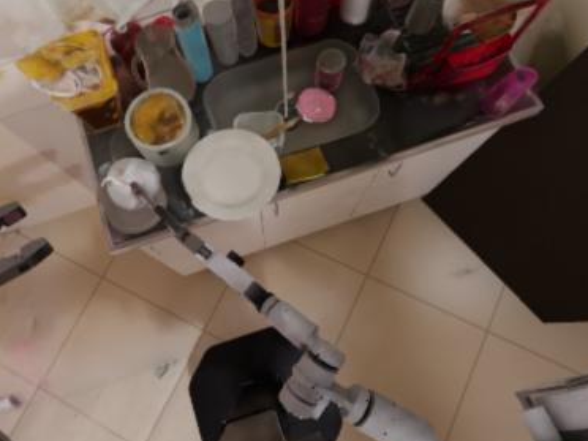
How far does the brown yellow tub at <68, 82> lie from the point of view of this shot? 89.3 centimetres or so.
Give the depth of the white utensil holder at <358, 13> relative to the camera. It's about 111.7 centimetres away.
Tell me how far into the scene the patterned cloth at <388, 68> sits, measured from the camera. Approximately 108.8 centimetres.
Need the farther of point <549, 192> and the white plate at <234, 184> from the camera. Point <549, 192> lies farther out.
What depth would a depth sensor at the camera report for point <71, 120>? About 122.2 centimetres.
